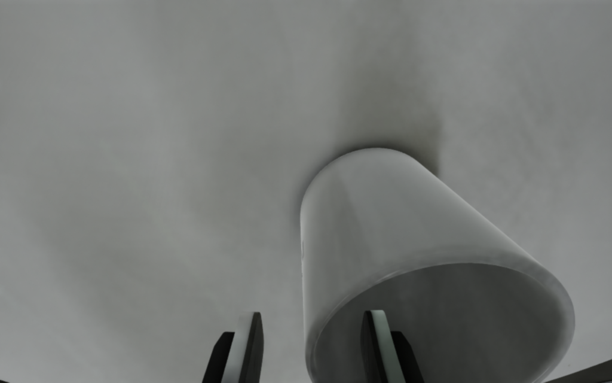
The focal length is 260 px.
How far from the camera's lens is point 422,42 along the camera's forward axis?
0.127m

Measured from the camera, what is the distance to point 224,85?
13.4 centimetres

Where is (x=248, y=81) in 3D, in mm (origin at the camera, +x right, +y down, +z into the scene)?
(-29, -56, 133)

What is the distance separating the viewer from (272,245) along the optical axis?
0.178 meters

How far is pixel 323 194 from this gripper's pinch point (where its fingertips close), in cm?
5.5

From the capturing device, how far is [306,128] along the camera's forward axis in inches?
5.67

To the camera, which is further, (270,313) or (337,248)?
(270,313)

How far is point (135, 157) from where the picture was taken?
0.150 metres

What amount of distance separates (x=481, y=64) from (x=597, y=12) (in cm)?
5.3

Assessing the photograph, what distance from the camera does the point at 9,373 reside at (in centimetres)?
23.8

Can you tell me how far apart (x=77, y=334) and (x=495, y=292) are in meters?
0.297

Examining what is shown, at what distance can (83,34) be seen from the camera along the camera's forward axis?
124 millimetres

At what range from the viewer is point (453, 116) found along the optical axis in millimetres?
142

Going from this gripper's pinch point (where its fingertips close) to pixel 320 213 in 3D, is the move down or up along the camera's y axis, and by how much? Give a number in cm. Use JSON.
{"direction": "up", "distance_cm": 4.1}

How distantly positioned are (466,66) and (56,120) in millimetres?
216

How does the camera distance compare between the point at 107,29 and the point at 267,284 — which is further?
the point at 267,284

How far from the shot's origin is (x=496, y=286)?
0.107 m

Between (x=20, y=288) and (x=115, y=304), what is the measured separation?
6.7 cm

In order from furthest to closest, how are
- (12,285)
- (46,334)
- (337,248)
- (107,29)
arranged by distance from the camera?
(46,334) > (12,285) > (107,29) > (337,248)

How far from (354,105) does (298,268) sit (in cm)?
11.6

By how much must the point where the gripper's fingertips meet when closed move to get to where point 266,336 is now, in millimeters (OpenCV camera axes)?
(-36, 71, 118)

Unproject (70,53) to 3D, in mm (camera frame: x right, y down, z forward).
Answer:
(-115, -67, 127)

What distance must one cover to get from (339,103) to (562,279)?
0.697 feet

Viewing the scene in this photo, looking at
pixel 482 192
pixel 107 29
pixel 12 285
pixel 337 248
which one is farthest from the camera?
pixel 12 285

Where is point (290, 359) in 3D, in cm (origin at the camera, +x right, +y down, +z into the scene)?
(-1.4, 15.0, 23.3)

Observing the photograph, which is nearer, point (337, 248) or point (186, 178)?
point (337, 248)

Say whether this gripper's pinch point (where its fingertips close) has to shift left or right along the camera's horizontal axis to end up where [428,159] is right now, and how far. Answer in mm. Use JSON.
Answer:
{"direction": "right", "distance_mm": 69}
